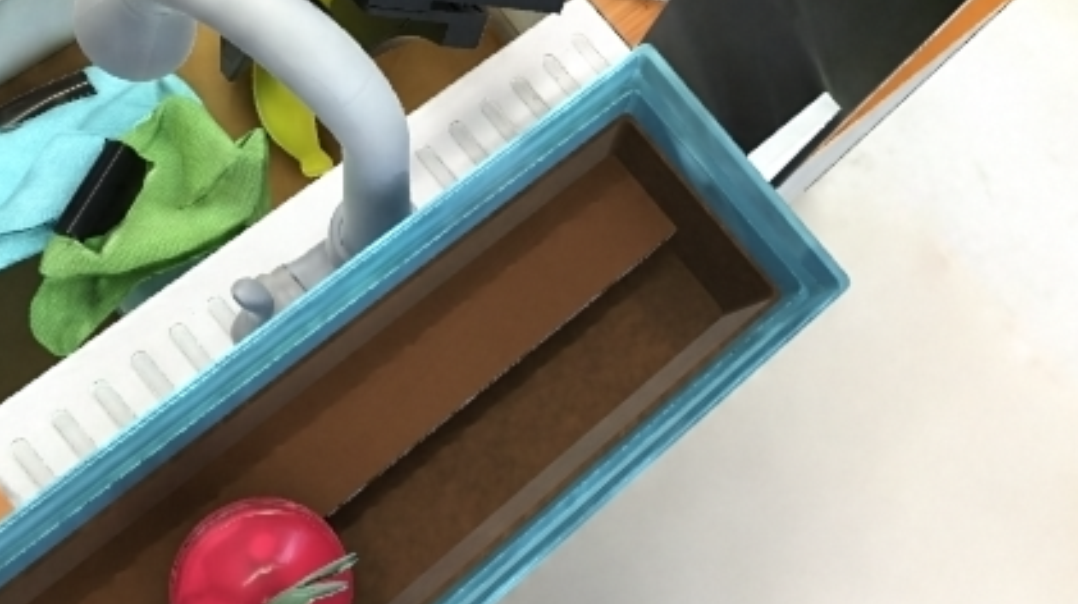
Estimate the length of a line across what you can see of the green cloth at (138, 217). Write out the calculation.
Actual span: about 5.4 cm
Edges: (97, 158), (174, 268)
Span in pixels = sqrt((174 - 97)^2 + (268 - 158)^2) = 134 px
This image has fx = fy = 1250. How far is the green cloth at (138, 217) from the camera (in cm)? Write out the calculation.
Distance = focal length * actual span / span in pixels = 1250 * 5.4 / 134 = 50.4 cm
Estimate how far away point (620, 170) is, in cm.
43.0
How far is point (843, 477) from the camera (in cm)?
115.8
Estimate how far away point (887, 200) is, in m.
1.239
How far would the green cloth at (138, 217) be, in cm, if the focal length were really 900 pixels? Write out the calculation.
Distance = focal length * actual span / span in pixels = 900 * 5.4 / 134 = 36.3 cm
